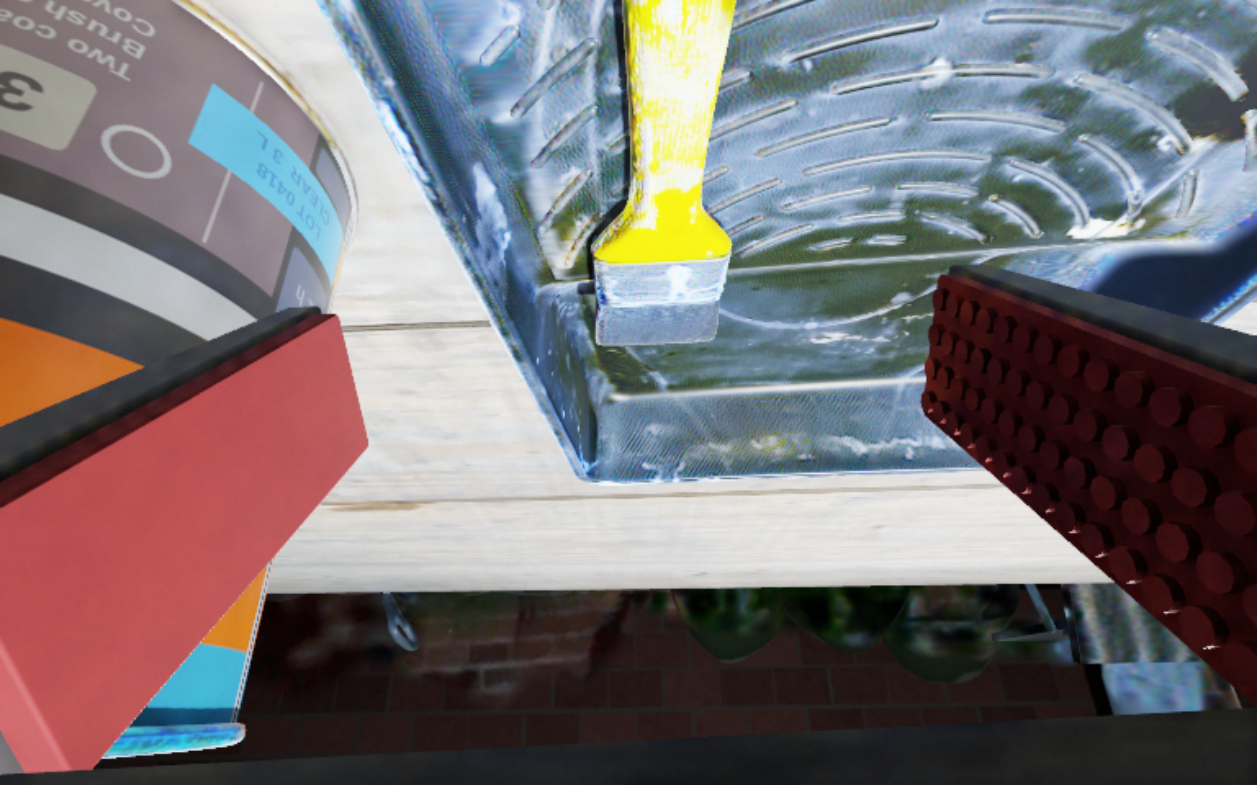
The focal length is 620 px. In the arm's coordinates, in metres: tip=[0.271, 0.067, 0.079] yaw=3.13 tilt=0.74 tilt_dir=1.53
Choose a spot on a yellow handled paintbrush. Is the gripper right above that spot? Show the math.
Yellow handled paintbrush: pixel (648, 280)
Where the gripper would land: (629, 72)
Gap right in the picture ≈ 0.004 m
Gap up in the picture ≈ -0.079 m
Picture right, in the arm's axes = (cos(yaw), sin(yaw)) = (cos(3.13), sin(3.13)) = (-1.000, 0.012)
Picture up, in the arm's axes = (-sin(yaw), cos(yaw)) = (-0.012, -1.000)
Move = gap right × picture right + gap up × picture up = 0.004 × (-1.000, 0.012) + (-0.079) × (-0.012, -1.000) = (-0.003, 0.079) m
Target = tip + move = (0.271, 0.067) + (-0.003, 0.079) = (0.268, 0.146) m
Length of the move = √((-0.003)² + 0.079²) = 0.079 m
Lined up (within 0.02 m)? 0.079 ≥ 0.02, so no
